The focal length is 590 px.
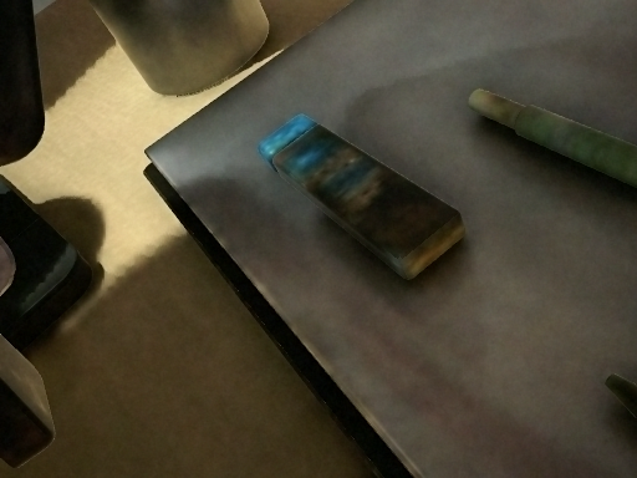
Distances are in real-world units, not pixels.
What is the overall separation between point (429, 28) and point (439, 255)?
0.11 m

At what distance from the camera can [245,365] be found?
6.66 inches

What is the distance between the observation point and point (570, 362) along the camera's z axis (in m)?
0.11

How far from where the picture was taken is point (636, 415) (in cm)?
9.8

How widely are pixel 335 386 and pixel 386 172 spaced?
56 mm

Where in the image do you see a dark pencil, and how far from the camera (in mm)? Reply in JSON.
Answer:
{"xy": [625, 390], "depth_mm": 100}

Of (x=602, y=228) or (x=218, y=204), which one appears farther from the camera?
(x=218, y=204)

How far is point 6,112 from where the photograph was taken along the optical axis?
7.2 centimetres

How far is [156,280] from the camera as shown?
8.25 inches

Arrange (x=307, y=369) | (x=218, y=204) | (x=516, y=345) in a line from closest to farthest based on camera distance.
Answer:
(x=516, y=345), (x=307, y=369), (x=218, y=204)

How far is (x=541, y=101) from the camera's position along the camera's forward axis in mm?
163

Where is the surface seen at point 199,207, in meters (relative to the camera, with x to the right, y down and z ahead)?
(-0.038, -0.010, 0.192)

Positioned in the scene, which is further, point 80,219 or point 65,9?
point 65,9

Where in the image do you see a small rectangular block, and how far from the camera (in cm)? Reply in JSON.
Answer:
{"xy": [321, 154], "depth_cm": 17.0}

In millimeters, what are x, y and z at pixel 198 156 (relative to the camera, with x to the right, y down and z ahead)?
(-43, -30, 213)

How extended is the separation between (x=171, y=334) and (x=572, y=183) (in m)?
0.12

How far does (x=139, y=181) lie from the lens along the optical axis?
0.26 meters

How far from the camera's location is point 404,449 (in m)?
0.11

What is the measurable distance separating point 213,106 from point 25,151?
0.16m
